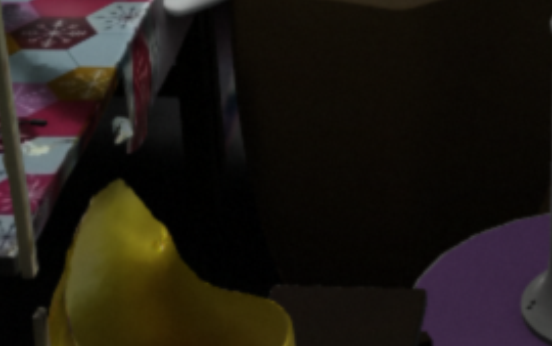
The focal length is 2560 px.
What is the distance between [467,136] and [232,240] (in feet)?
1.885

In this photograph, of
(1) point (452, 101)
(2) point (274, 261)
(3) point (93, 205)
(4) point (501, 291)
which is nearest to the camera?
(3) point (93, 205)

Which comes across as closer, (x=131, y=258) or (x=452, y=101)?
(x=131, y=258)

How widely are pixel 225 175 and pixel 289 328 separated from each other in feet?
4.958

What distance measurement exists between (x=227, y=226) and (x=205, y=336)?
1.189 m

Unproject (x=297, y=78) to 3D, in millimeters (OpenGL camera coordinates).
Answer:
(32, 140, -3813)

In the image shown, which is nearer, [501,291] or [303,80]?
[501,291]

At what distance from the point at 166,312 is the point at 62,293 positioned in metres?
0.244

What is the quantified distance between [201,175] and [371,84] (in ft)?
1.955

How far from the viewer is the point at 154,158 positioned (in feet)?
14.838

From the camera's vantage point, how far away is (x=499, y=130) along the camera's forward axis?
3.850 m

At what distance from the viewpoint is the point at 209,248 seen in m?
4.220

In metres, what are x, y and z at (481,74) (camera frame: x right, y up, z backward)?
(0.303, 0.145, -3.786)

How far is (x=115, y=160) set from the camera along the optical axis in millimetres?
4526

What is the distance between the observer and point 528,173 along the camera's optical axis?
3922 mm

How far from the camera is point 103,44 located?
317.9 cm

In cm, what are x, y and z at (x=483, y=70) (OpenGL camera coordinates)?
(30.6, 15.1, -378.5)

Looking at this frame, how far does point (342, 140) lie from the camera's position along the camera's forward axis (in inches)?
150.71

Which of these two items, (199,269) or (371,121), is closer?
(371,121)

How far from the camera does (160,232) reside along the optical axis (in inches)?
122.66

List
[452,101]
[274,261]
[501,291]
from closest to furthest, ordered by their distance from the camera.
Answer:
[501,291] → [452,101] → [274,261]

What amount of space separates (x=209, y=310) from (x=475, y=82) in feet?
2.821

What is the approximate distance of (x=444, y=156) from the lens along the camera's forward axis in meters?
3.818
